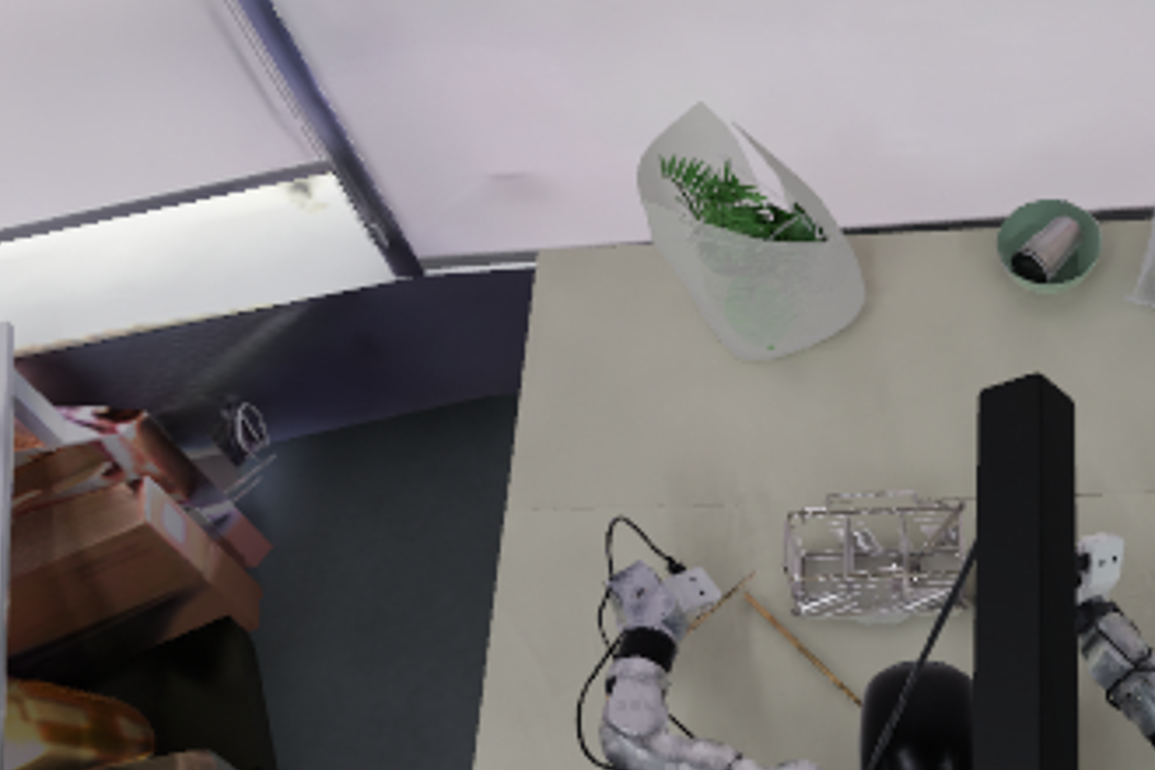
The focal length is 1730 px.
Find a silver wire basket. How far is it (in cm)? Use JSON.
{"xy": [859, 600], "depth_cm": 208.0}
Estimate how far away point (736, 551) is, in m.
2.152
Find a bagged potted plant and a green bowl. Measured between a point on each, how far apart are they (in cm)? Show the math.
Bagged potted plant: at (775, 302), depth ≈ 207.8 cm
Green bowl: at (1013, 225), depth ≈ 226.8 cm
Offset across the image ≈ 33.1 cm
Depth offset = 226.8 − 207.8 = 19.0 cm
Total distance = √(offset across the image² + depth offset²) = √(33.1² + 19.0²) = 38.2 cm
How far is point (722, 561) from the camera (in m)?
2.148
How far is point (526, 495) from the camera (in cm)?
222.2
